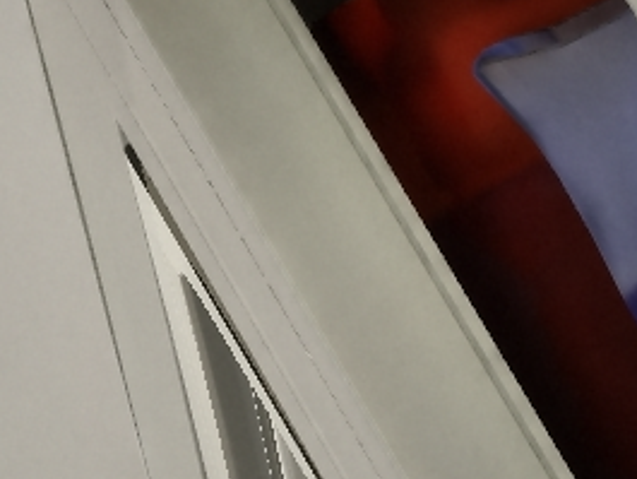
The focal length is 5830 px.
### Depth reading at pixel (39, 8), in mm? Leave out the unit.
656

### What distance is pixel (549, 217) from the camera at, in mm? Leave out the unit.
577

### Which is the more faraway one, pixel (63, 309) or pixel (453, 263)?
pixel (63, 309)

